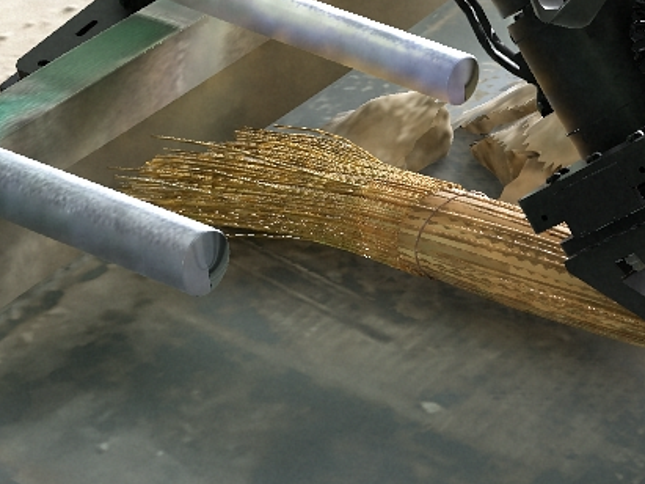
Estimate the distance between the camera and the spot at pixel (496, 344). Tell me briefly. Roughly 78.3 centimeters from the viewpoint.
Tell me if the spot at pixel (363, 393) is farther away than the spot at pixel (322, 74). No.
Estimate the camera's range to the spot at pixel (74, 376). Tell me briefly. The camera is 78.1 centimeters from the spot at pixel (74, 376).
From this vantage point, how far off is the spot at pixel (182, 18)? Tell me briefly. I'd say 86.4 centimeters.
Find the depth of the spot at pixel (474, 25). Tell me briefly. 77.7 centimeters or so.
What's the as-the-crow-flies distance from the spot at pixel (474, 25) to the spot at pixel (363, 393)? Tell me briefly. That's roughly 14.2 centimeters.
